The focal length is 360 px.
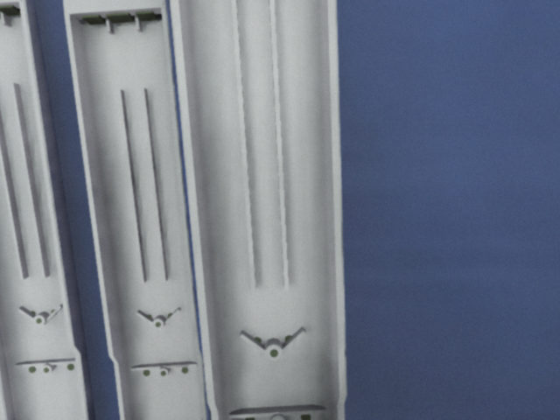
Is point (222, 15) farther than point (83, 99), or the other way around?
point (83, 99)

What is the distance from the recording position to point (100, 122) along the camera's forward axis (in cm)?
10.6

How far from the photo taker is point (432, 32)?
11.4 centimetres

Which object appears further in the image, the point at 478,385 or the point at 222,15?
the point at 478,385

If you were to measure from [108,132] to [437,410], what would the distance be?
14.4 cm

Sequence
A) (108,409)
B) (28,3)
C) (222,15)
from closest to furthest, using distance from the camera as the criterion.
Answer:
1. (222,15)
2. (28,3)
3. (108,409)

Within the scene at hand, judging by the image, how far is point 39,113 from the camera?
98mm

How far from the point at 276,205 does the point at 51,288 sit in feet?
0.288

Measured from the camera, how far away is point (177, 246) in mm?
115

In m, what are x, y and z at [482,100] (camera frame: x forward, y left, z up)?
(0.117, -0.063, 0.034)

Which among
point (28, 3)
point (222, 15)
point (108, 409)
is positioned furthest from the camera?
point (108, 409)

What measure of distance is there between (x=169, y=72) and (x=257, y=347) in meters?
0.076

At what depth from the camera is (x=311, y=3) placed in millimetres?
68

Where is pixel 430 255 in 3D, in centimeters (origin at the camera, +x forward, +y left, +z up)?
(12.2, -4.9, -1.5)

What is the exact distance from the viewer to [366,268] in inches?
4.79

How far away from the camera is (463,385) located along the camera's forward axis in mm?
129

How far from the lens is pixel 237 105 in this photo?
72 mm

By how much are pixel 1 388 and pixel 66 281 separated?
0.043 m

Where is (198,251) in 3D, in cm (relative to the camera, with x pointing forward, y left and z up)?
(6.7, 1.5, -0.8)

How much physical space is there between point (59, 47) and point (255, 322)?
0.101m

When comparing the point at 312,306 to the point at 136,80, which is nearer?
the point at 312,306

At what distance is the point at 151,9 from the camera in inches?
3.80
